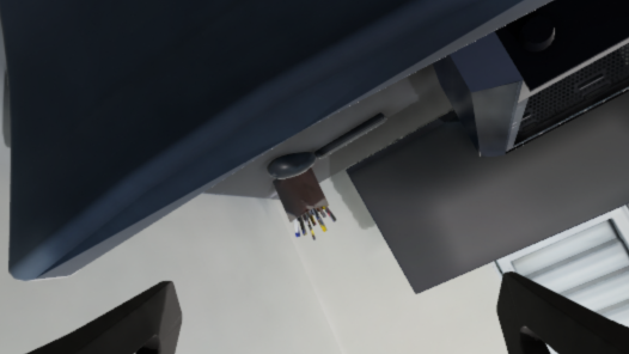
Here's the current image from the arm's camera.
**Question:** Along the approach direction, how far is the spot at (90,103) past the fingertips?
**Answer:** 22.7 cm

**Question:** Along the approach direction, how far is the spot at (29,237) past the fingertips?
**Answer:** 15.7 cm

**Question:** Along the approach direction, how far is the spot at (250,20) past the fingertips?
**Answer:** 20.6 cm

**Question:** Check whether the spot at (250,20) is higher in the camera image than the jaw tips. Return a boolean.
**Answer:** true

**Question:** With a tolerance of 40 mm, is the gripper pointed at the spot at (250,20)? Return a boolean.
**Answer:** false

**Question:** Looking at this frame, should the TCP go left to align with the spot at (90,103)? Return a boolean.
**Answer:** true

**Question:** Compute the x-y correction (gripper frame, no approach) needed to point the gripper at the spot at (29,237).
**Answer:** left by 21.4 cm; down by 8.6 cm

